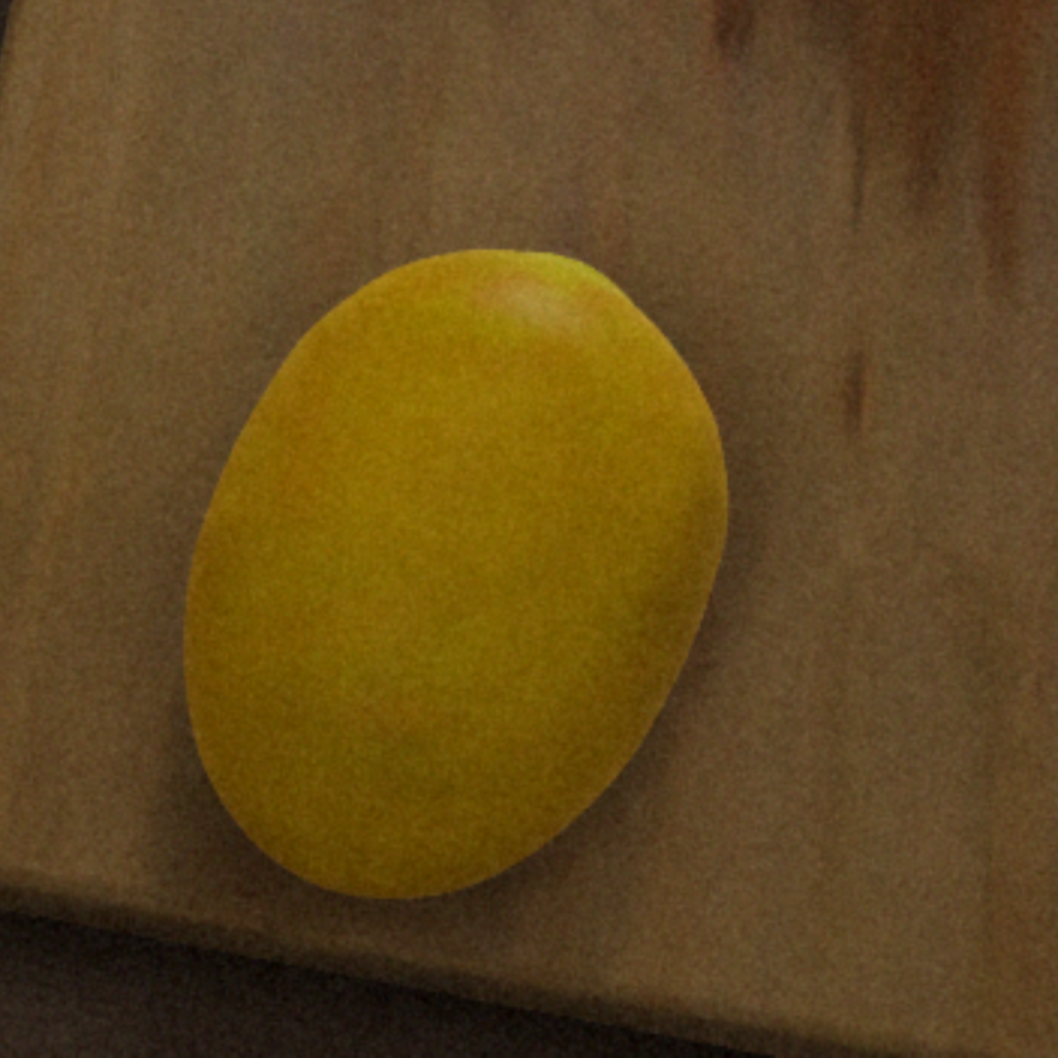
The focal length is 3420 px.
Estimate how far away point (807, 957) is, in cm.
45.9
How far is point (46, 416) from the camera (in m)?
0.47
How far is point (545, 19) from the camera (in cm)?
52.4
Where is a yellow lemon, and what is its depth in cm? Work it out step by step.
Location: (521, 623)
Opposite edges: (297, 877), (599, 273)
Span in the image = √((599 - 297)² + (877 - 273)²) = 675 px
Real span ≈ 8.5 cm
Depth = focal length × real span / span in the image = 3420 × 8.5 / 675 = 43.1 cm
